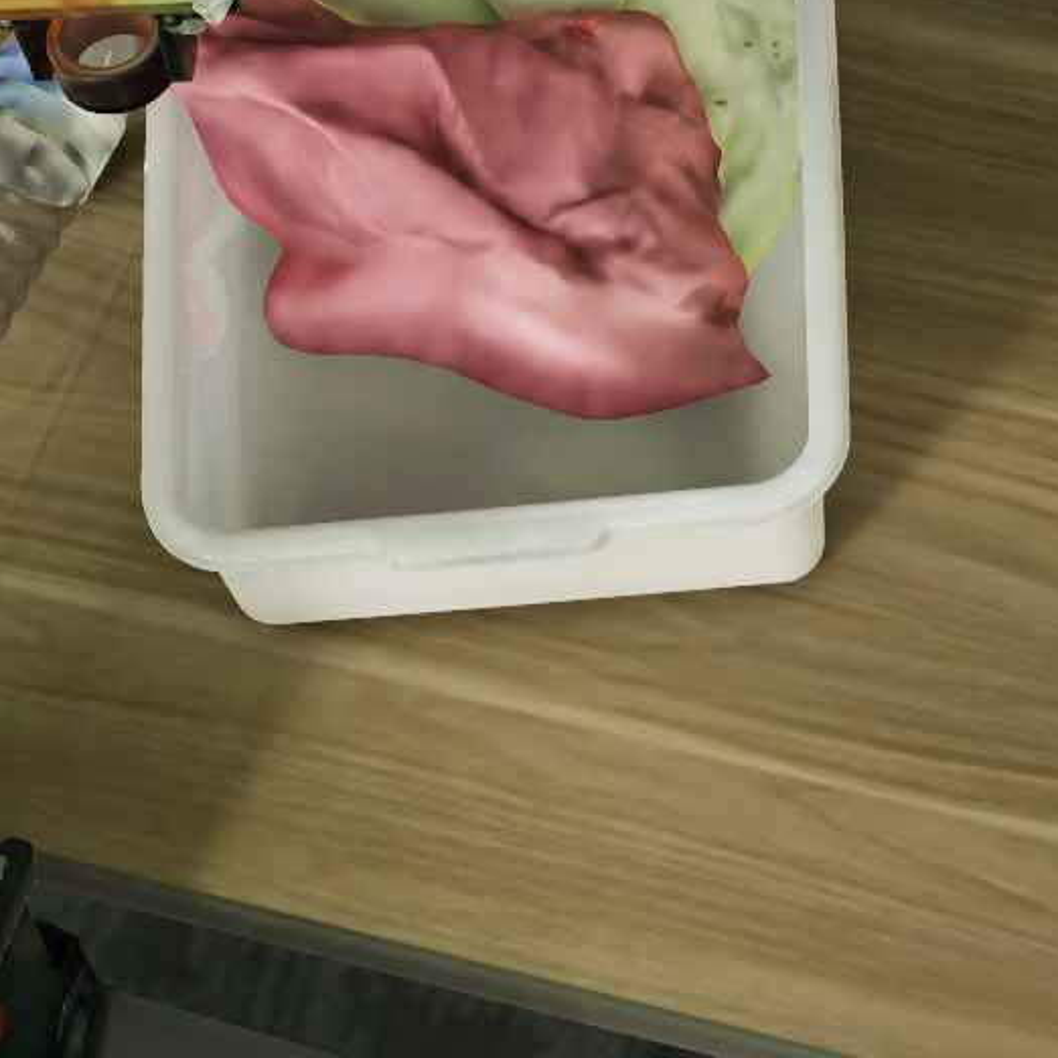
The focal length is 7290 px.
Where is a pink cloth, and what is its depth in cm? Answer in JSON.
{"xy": [594, 167], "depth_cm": 283.3}
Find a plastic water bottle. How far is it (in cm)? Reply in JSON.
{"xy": [39, 171], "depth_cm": 288.7}
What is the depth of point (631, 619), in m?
2.794
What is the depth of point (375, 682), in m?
2.800
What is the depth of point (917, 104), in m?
2.893
